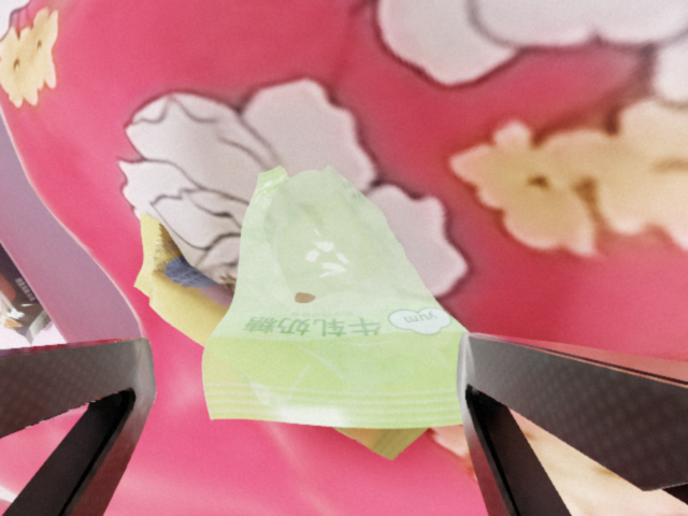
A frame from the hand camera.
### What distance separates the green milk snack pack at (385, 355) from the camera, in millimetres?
It's 99 millimetres away.

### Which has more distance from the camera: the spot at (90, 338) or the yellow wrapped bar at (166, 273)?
Looks like the spot at (90, 338).

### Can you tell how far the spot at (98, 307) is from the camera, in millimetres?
About 160 millimetres.

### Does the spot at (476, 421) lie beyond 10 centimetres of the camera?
No.

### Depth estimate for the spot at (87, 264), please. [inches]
About 6.3 inches.

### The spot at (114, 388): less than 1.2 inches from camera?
No.

